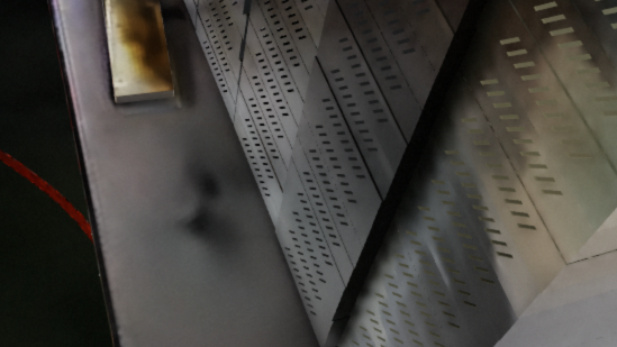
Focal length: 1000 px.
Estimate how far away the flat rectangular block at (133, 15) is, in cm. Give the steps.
Real size ≈ 4.8 cm
Opposite edges: (104, 20), (161, 12)
Size in pixels = √((161 - 104)² + (20 - 12)²) = 58 px
Distance = focal length · real size / size in pixels = 1000 · 4.8 / 58 = 82.8 cm
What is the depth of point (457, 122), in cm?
41.7
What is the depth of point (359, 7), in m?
0.472
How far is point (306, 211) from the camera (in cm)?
63.4
